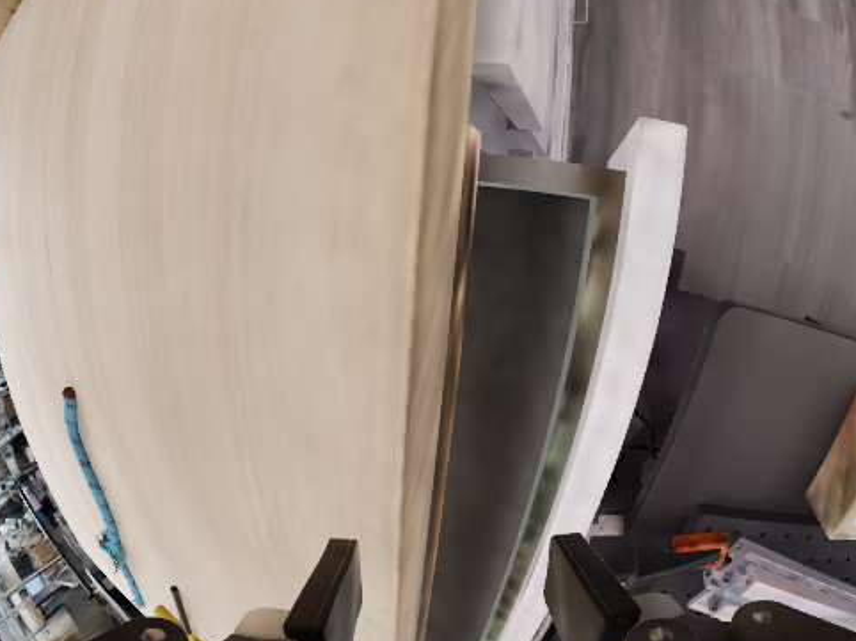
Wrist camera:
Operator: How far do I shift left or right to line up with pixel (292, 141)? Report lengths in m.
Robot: 0.045 left
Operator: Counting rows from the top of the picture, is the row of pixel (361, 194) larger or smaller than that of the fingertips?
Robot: smaller
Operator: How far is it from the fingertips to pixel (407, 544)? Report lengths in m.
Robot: 0.059
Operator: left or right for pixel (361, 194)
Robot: left
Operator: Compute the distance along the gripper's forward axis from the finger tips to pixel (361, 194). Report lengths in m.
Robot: 0.006
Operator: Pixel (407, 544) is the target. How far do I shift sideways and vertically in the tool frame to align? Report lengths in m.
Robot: 0.016 left, 0.023 down
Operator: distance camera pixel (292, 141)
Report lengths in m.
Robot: 0.101
